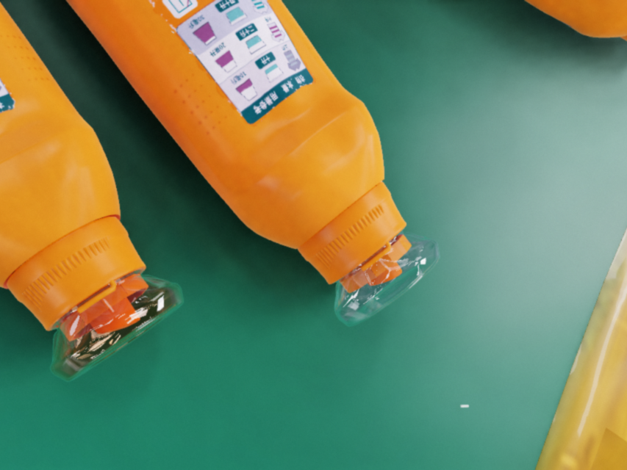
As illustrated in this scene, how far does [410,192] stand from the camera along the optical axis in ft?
1.169

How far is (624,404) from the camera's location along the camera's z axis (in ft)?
1.181

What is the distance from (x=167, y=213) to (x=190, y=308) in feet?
0.170

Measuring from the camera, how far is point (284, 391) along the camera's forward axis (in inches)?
12.31

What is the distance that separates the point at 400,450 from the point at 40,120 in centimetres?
24.1

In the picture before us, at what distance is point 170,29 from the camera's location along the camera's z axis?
26.9 cm

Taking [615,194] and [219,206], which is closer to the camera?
[219,206]

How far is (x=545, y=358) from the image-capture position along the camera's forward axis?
35.6 centimetres

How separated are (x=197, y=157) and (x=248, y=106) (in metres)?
0.036

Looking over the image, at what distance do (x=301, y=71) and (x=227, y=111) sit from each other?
43mm

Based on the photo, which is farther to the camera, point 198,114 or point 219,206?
point 219,206

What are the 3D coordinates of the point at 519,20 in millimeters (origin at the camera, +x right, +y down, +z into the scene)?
(141, -147, 406)

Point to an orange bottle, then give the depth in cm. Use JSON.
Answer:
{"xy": [331, 171], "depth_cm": 27.0}

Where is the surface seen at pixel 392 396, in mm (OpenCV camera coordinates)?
(44, 89, 327)

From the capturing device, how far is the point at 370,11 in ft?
1.233

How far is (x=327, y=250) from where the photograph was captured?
0.285 metres

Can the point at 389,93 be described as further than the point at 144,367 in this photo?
Yes

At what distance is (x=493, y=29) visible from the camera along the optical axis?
0.398 meters
